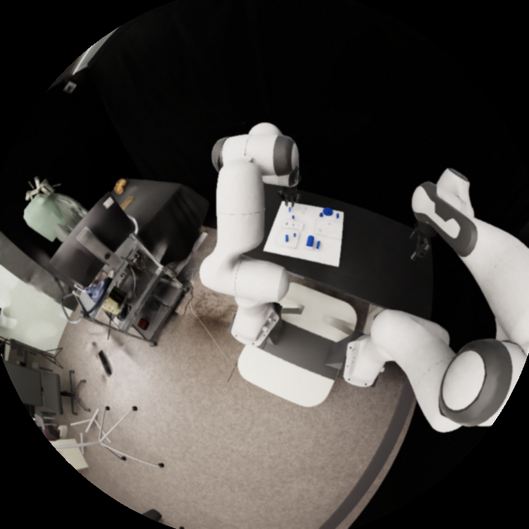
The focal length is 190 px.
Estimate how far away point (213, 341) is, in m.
1.537
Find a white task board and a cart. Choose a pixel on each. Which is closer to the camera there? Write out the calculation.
White task board: pixel (332, 227), depth ≈ 98.3 cm
Cart: pixel (103, 224), depth ≈ 84.2 cm
Depths: 84.2 < 98.3
Closer: cart
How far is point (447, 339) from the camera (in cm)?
30.8
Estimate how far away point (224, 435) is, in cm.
110.0
